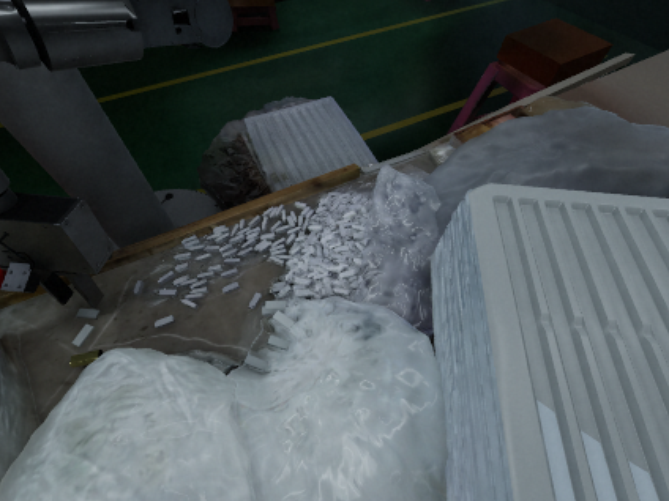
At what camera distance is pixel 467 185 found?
502 mm

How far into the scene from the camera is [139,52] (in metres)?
0.358

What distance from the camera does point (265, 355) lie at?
45.5cm

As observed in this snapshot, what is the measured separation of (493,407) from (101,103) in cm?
241.0

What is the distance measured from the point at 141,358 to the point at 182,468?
16.4 centimetres

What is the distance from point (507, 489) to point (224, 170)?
3.044 ft

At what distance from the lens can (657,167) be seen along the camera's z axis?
1.640ft

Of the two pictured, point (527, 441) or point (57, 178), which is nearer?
point (527, 441)

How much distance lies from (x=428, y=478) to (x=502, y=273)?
0.199 meters

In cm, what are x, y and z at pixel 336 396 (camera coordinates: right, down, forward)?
(0.0, 15.6, 34.4)

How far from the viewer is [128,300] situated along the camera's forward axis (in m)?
0.495

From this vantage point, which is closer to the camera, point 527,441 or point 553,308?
point 527,441

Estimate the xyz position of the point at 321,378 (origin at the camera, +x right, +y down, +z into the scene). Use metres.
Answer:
(-0.017, 0.143, 0.356)

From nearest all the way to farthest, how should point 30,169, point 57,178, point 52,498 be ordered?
point 52,498, point 57,178, point 30,169

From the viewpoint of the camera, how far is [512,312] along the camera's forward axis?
260mm

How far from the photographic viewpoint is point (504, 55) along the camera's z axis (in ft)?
4.155

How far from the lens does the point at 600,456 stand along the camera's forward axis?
21.3 cm
